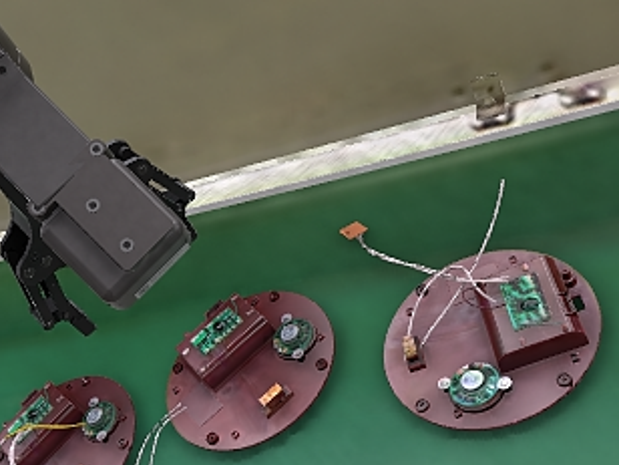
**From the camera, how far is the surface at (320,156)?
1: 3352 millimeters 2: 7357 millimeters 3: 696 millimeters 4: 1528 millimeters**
3

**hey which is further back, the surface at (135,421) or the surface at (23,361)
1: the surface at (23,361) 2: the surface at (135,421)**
1

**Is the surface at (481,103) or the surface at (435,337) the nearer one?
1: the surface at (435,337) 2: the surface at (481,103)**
1

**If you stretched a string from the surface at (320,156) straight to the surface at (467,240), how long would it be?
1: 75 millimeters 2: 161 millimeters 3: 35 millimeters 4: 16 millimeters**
2

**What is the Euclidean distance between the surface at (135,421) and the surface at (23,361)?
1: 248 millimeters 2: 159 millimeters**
2

